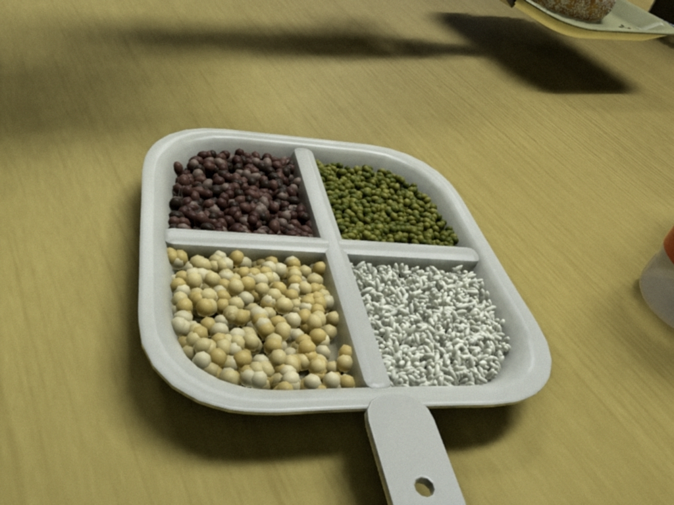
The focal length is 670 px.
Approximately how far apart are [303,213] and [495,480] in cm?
13.7

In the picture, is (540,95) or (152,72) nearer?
(152,72)

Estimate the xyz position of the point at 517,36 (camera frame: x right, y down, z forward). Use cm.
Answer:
(17.7, -21.1, 65.1)

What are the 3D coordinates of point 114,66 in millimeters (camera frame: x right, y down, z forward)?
(-133, -111, 398)

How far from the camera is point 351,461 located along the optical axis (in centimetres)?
23.0

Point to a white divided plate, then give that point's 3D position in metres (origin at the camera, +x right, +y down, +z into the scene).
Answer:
(401, 435), at (0.021, 0.059, 0.213)

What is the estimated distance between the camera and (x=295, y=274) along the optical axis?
268 millimetres

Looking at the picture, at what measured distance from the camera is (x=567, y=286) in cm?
34.6

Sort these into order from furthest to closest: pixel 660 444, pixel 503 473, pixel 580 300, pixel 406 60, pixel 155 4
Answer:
pixel 406 60, pixel 155 4, pixel 580 300, pixel 660 444, pixel 503 473

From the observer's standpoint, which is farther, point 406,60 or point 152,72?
point 406,60

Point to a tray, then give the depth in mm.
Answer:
(621, 27), 595 mm

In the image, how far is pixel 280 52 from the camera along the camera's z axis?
18.72 inches

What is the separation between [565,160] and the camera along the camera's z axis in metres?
0.463

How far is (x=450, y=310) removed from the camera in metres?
0.280

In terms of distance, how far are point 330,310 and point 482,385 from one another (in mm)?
65

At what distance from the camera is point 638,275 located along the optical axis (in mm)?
372

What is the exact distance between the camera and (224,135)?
0.326 meters

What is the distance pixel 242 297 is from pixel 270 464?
64 mm
